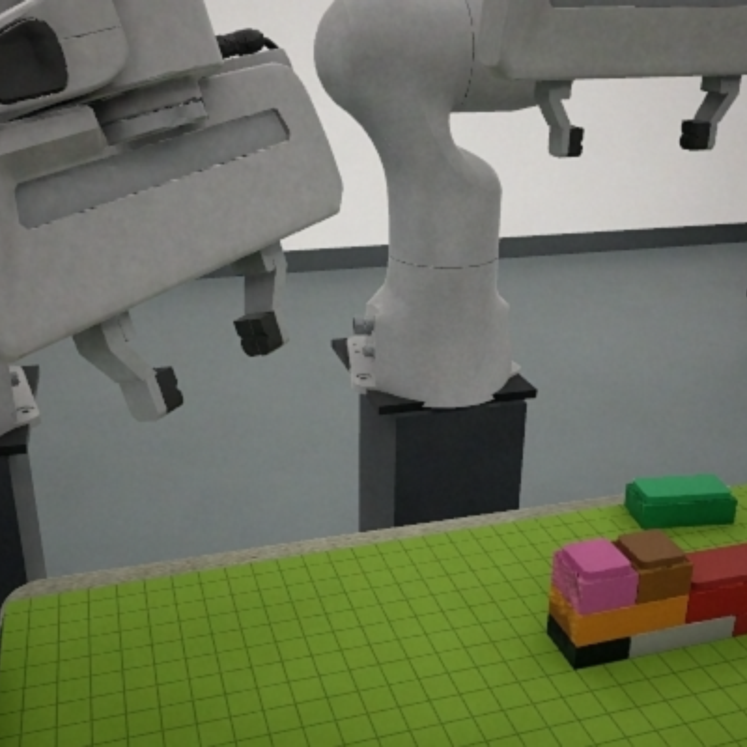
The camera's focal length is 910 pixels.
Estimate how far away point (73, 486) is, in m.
2.230
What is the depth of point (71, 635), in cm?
49.3
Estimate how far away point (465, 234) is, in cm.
85.8
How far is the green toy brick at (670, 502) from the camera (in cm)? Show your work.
Actual size ≈ 7.1 cm
Endpoints: (623, 505), (735, 498)
Size in pixels = √((735 − 623)² + (505 − 498)²) = 112 px
Distance from the camera = focal length × actual size ÷ size in pixels = 910 × 7.1 ÷ 112 = 57.7 cm
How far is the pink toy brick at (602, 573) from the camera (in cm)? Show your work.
Actual size ≈ 4.4 cm
Endpoints: (552, 584), (632, 568)
Size in pixels = √((632 − 552)² + (584 − 568)²) = 82 px
Distance from the camera = focal length × actual size ÷ size in pixels = 910 × 4.4 ÷ 82 = 48.8 cm
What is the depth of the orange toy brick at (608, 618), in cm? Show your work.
Actual size ≈ 6.7 cm
Endpoints: (551, 613), (680, 625)
Size in pixels = √((680 − 551)² + (625 − 613)²) = 130 px
Distance from the camera = focal length × actual size ÷ size in pixels = 910 × 6.7 ÷ 130 = 46.9 cm
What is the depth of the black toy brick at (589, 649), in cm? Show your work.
Actual size ≈ 3.7 cm
Endpoints: (550, 638), (621, 659)
Size in pixels = √((621 − 550)² + (659 − 638)²) = 74 px
Distance from the camera = focal length × actual size ÷ size in pixels = 910 × 3.7 ÷ 74 = 45.5 cm
